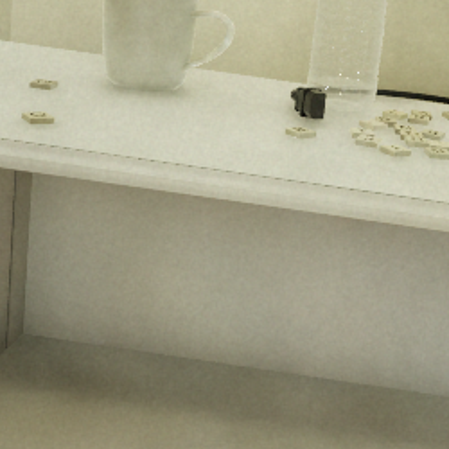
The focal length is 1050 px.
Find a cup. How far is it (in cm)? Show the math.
Position in the image: (142, 2)
Edges: (102, 30), (234, 30)
Apparent size = 234 - 102 = 132 px
Real size ≈ 11.5 cm
Depth = focal length * real size / apparent size = 1050 * 11.5 / 132 = 91.5 cm
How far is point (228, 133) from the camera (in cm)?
81.7
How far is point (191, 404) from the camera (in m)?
1.021
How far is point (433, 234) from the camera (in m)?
1.074
